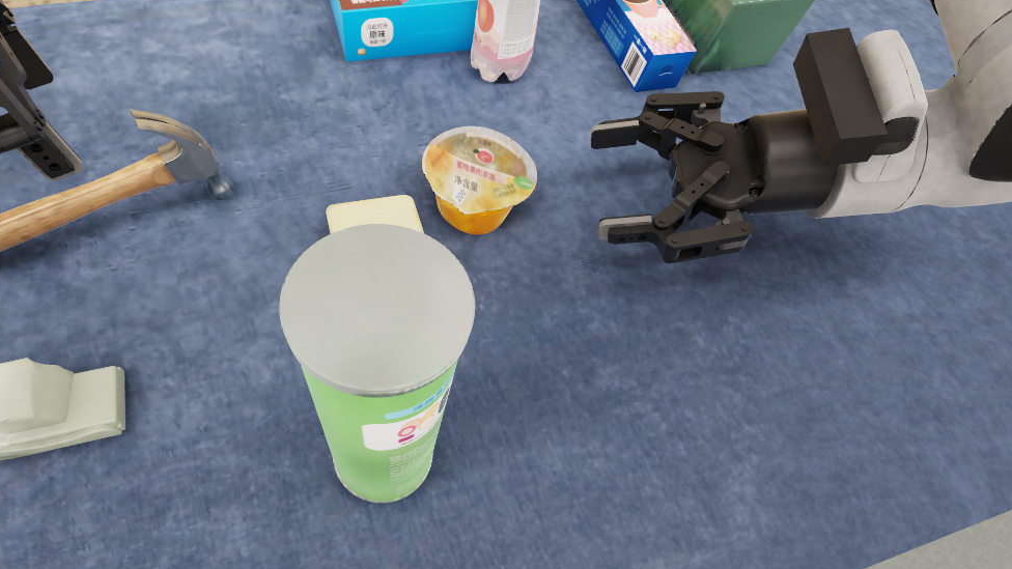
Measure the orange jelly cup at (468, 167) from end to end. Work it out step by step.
Real size ≈ 9.5 cm
Endpoints: (437, 136), (510, 210)
Size in pixels = √((510 − 437)² + (210 − 136)²) = 104 px
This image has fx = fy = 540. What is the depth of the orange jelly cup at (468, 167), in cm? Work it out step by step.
Depth = focal length × real size ÷ size in pixels = 540 × 9.5 ÷ 104 = 49.3 cm
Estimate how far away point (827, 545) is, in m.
0.370
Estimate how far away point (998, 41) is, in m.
0.303
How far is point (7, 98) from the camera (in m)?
0.267
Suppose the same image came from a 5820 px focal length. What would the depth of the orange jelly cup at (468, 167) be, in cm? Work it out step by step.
Depth = focal length × real size ÷ size in pixels = 5820 × 9.5 ÷ 104 = 531.6 cm
